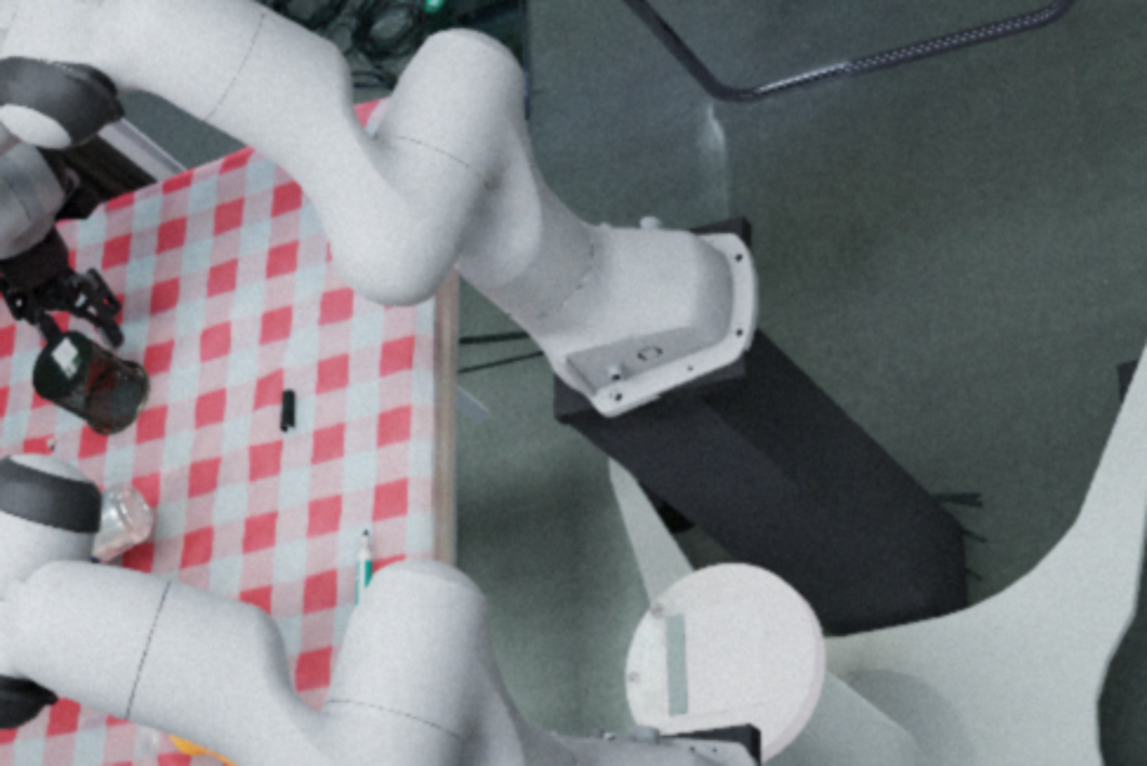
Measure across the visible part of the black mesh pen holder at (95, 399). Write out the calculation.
Physical size ≈ 12.9 cm
Edges: (37, 355), (141, 410)
Size in pixels = √((141 - 37)² + (410 - 355)²) = 118 px
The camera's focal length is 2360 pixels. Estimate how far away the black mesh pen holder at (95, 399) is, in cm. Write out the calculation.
Depth = focal length · physical size / size in pixels = 2360 · 12.9 / 118 = 258.0 cm
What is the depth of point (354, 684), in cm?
176.8
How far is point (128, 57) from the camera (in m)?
1.966
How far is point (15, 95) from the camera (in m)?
1.981
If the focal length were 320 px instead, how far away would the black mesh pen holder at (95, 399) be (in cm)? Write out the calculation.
Depth = focal length · physical size / size in pixels = 320 · 12.9 / 118 = 35.0 cm
